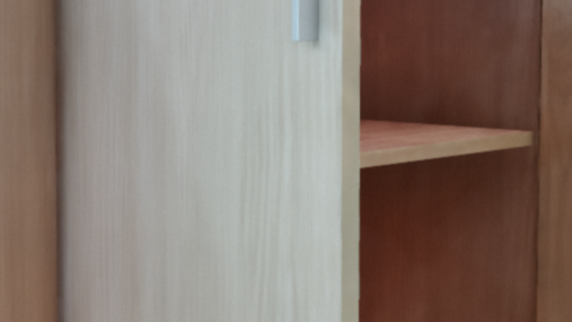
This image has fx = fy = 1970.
range to the spot at 395,225:
2.7 m
range to the spot at 565,1:
2.5 m
range to the spot at 481,113:
2.6 m
range to the spot at 562,276:
2.5 m
range to the spot at 454,283:
2.6 m
range to the spot at 265,257:
1.6 m
range the spot at 562,276 to the spot at 565,1:
0.4 m
